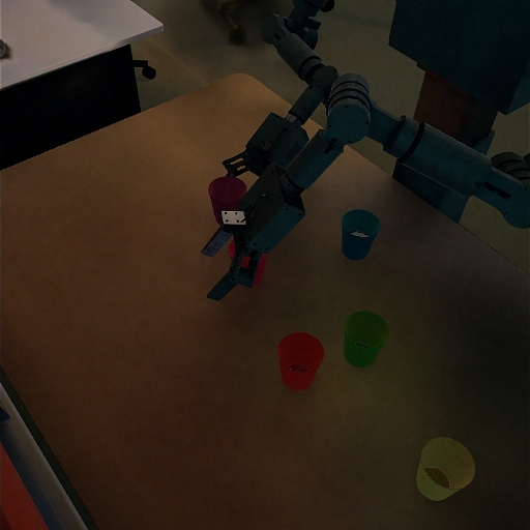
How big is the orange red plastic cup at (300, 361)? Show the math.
Physical span ≈ 9.9 cm
Endpoints: (300, 332), (300, 390)
Span in pixels = 390 - 332 = 58 px
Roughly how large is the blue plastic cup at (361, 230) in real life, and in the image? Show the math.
Physical span ≈ 10.3 cm
Endpoints: (361, 209), (361, 259)
Span in pixels = 259 - 209 = 50 px
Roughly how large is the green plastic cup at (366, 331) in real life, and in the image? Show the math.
Physical span ≈ 9.8 cm
Endpoints: (366, 310), (366, 366)
Span in pixels = 366 - 310 = 56 px
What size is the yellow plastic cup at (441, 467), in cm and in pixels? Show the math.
Physical span ≈ 9.4 cm
Endpoints: (416, 480), (469, 453)
Span in pixels = √((469 - 416)² + (480 - 453)²) = 59 px
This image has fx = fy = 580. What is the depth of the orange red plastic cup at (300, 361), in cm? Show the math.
Depth = focal length · physical span / span in pixels = 580 · 9.9 / 58 = 99.0 cm
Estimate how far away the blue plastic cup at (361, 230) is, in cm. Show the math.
Depth = focal length · physical span / span in pixels = 580 · 10.3 / 50 = 119.5 cm
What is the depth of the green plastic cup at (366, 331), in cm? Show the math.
Depth = focal length · physical span / span in pixels = 580 · 9.8 / 56 = 101.5 cm
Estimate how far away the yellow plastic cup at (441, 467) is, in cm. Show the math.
Depth = focal length · physical span / span in pixels = 580 · 9.4 / 59 = 92.4 cm
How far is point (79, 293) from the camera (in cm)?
111.0
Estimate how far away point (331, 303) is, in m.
1.113
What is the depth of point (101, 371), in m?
1.003
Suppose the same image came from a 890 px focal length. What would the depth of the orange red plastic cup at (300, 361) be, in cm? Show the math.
Depth = focal length · physical span / span in pixels = 890 · 9.9 / 58 = 151.9 cm
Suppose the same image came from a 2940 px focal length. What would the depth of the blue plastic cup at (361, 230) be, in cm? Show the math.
Depth = focal length · physical span / span in pixels = 2940 · 10.3 / 50 = 605.6 cm
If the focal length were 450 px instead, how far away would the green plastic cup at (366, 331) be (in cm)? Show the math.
Depth = focal length · physical span / span in pixels = 450 · 9.8 / 56 = 78.8 cm
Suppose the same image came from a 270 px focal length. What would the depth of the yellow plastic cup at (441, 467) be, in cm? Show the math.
Depth = focal length · physical span / span in pixels = 270 · 9.4 / 59 = 43.0 cm
